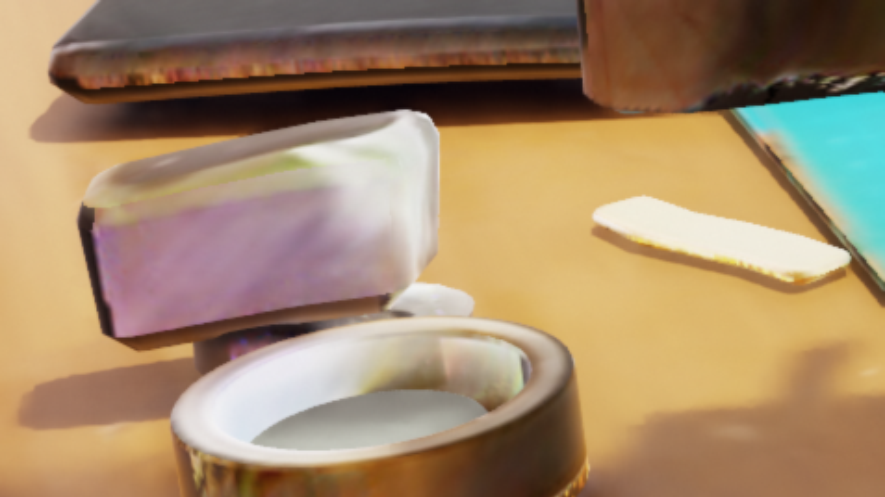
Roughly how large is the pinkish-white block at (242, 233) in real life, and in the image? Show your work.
Real size: about 4.3 cm
Edges: (85, 259), (439, 202)
Apparent size = sqrt((439 - 85)^2 + (259 - 202)^2) = 359 px
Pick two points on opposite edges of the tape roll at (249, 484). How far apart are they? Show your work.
Real size: about 4.6 cm
Edges: (178, 480), (582, 415)
Apparent size = sqrt((582 - 178)^2 + (480 - 415)^2) = 409 px
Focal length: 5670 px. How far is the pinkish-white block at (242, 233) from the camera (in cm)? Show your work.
Distance = focal length * real size / apparent size = 5670 * 4.3 / 359 = 67.9 cm
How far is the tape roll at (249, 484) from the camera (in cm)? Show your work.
Distance = focal length * real size / apparent size = 5670 * 4.6 / 409 = 63.8 cm
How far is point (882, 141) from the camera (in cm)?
72.3
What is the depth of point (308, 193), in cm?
67.4
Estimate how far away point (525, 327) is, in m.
0.65
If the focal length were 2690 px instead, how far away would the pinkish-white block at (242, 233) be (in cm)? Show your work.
Distance = focal length * real size / apparent size = 2690 * 4.3 / 359 = 32.2 cm
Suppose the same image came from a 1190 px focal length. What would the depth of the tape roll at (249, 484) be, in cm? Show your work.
Distance = focal length * real size / apparent size = 1190 * 4.6 / 409 = 13.4 cm
